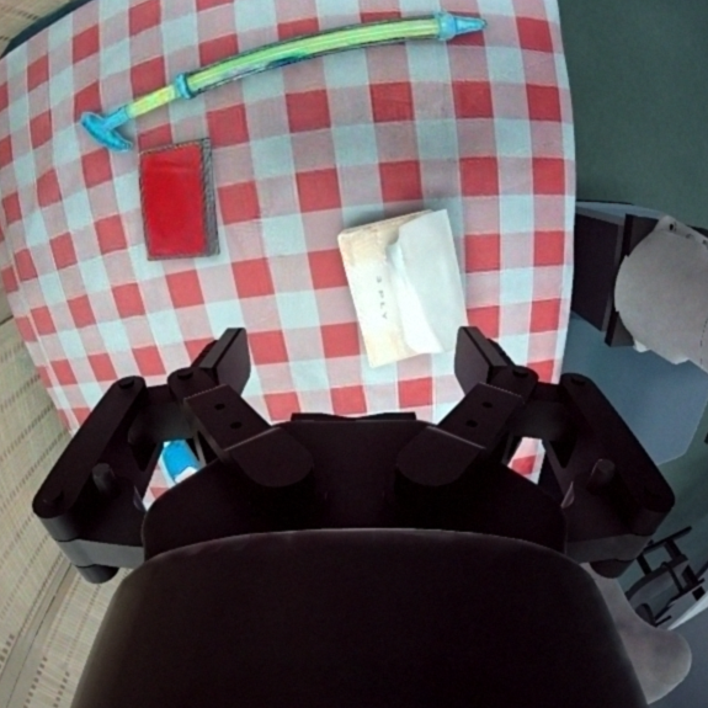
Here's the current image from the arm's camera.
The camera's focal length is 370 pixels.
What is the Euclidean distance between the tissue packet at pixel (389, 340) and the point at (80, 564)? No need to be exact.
32 centimeters
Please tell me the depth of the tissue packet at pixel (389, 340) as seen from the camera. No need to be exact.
36 centimeters
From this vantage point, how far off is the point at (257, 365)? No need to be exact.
42 centimeters
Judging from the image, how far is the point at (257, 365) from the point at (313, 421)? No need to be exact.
35 centimeters
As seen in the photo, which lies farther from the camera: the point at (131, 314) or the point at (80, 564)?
The point at (131, 314)
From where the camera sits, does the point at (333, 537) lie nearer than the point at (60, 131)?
Yes
